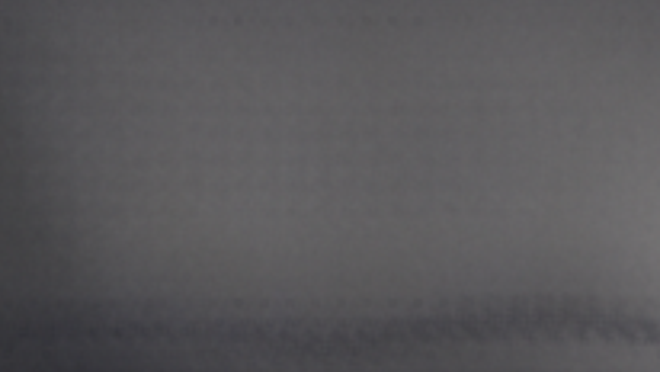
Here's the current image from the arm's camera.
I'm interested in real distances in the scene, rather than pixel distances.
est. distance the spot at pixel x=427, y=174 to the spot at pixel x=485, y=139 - 4 mm
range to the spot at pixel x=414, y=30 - 84 mm
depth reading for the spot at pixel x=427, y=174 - 94 mm
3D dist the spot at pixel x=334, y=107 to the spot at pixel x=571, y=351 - 23 mm
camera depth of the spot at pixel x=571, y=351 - 103 mm
